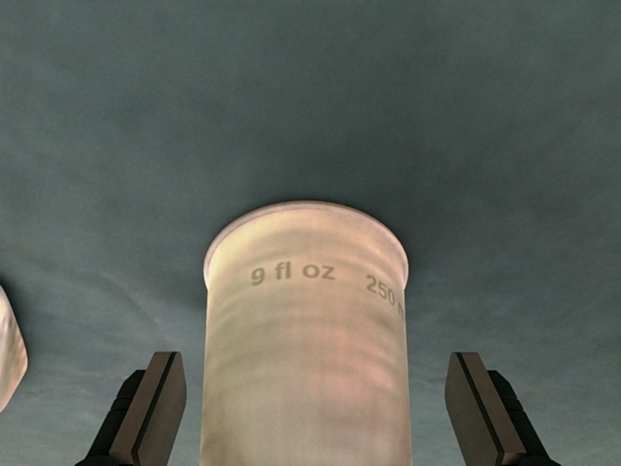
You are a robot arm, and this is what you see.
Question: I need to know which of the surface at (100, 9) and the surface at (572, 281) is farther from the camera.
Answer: the surface at (572, 281)

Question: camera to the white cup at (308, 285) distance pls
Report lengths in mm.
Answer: 127mm

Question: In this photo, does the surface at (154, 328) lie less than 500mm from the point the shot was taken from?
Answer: yes

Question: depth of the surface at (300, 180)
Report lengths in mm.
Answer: 141mm

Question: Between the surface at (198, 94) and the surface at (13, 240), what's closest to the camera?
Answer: the surface at (198, 94)

